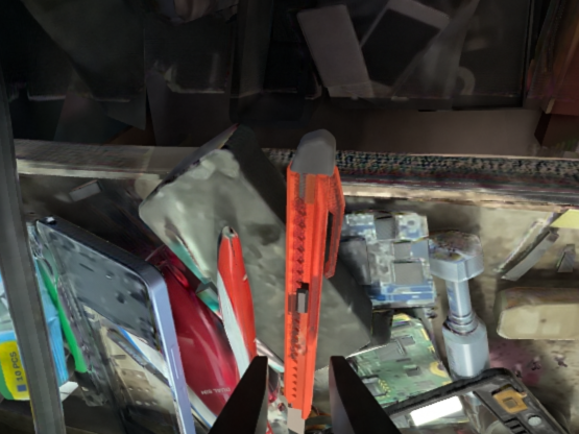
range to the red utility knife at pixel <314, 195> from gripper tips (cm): 5
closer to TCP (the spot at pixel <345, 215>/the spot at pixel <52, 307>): spot at pixel <345, 215>
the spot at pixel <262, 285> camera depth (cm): 16
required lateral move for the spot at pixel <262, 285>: left
